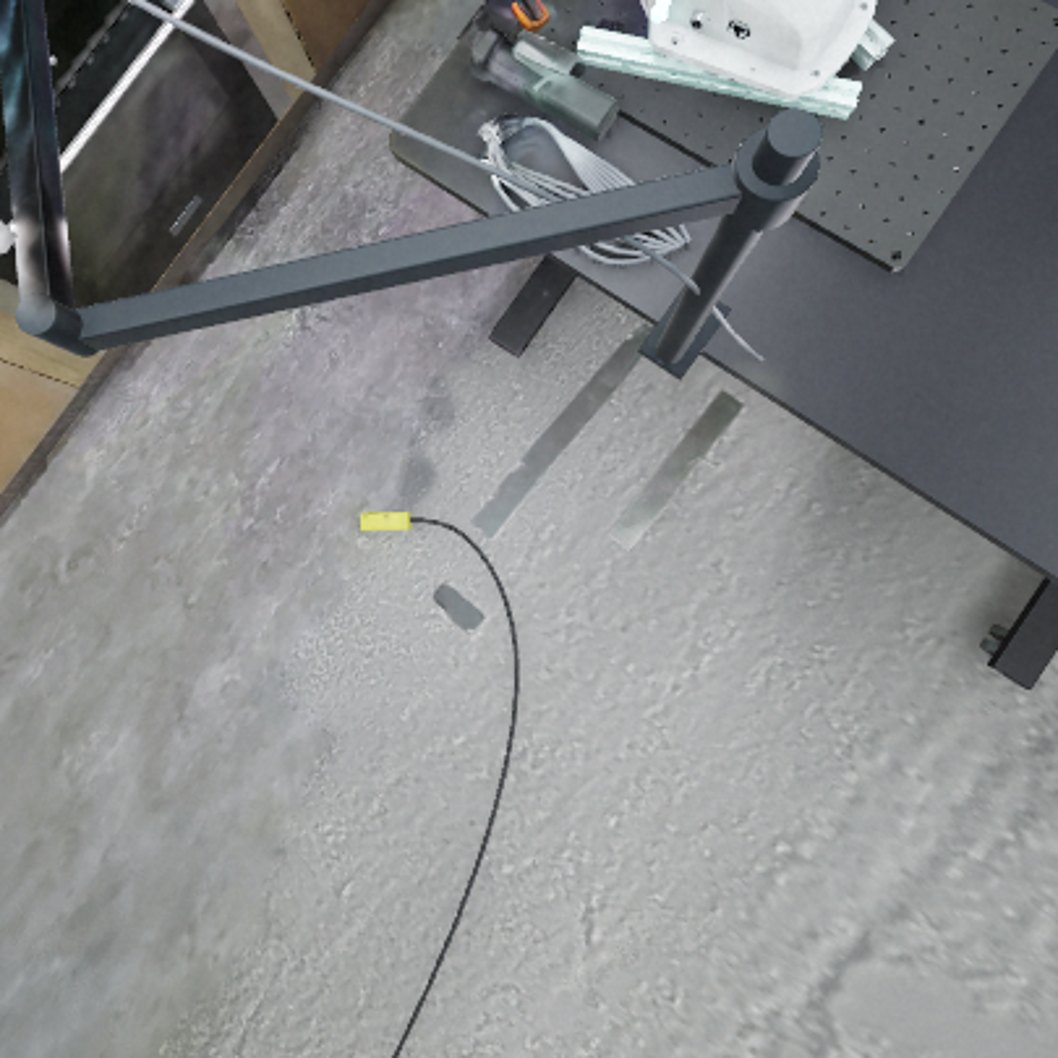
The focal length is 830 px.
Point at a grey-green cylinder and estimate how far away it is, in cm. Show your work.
Position in the image: (581, 108)
Endpoints: (480, 41), (616, 114)
Span in the image = √((616 - 480)² + (114 - 41)²) = 154 px
Actual span ≈ 15.8 cm
Depth = focal length · actual span / span in the image = 830 · 15.8 / 154 = 85.2 cm
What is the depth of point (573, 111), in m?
0.835
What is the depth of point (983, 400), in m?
0.775
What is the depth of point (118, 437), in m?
1.686
